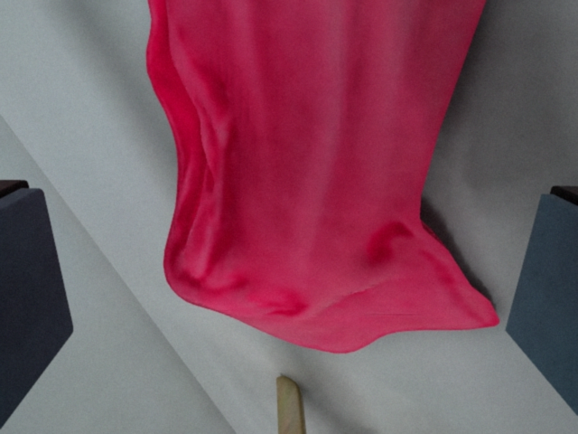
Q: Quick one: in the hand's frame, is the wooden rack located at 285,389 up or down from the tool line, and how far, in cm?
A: 20.7 centimetres down
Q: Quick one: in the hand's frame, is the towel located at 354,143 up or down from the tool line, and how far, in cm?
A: 1.3 centimetres up
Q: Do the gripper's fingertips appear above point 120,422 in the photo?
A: yes
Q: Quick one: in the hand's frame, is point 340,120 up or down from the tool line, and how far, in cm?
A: 1.9 centimetres up
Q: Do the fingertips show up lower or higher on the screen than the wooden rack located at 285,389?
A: higher
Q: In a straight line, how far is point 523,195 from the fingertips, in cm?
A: 7.7 centimetres
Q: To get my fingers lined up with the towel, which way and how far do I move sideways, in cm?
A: 1.8 centimetres right
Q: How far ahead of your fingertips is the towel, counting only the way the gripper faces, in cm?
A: 4.4 centimetres
